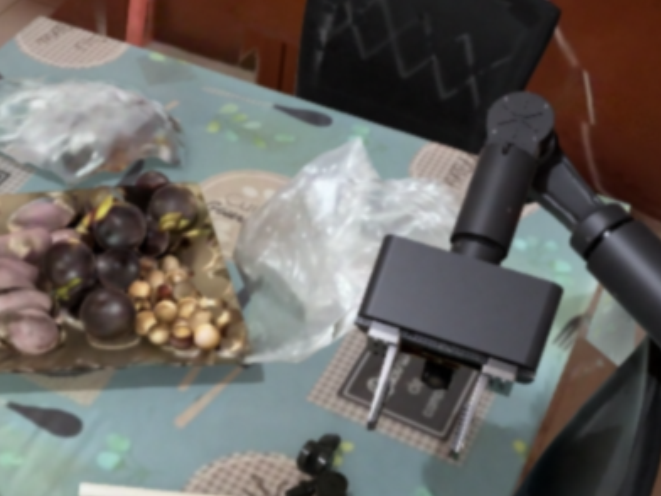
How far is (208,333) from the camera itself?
1.195 m

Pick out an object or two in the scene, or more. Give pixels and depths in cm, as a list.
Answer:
- pinkish sweet potato [49, 210]: 129.1 cm
- dark purple fruit [164, 208]: 131.2 cm

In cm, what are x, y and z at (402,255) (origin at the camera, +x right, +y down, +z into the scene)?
(5.7, 0.6, 94.1)

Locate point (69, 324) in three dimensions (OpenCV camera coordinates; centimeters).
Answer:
(-28.1, 8.3, 123.4)

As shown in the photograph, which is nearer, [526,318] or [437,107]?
[526,318]

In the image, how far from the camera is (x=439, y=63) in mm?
1694

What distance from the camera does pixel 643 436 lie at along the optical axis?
1015 mm

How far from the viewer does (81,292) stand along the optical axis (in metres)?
1.273

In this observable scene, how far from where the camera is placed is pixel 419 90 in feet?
5.677

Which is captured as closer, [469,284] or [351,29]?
[469,284]

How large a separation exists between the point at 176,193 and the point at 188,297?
13.9cm

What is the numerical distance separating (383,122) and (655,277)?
892 mm

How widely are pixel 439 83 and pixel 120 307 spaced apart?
69.5cm

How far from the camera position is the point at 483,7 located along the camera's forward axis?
1.634 metres

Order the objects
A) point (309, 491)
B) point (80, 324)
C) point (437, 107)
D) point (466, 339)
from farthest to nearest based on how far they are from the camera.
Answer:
point (437, 107)
point (80, 324)
point (309, 491)
point (466, 339)

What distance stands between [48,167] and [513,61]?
2.119ft

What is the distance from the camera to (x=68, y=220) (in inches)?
51.54

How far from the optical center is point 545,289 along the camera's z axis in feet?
3.036
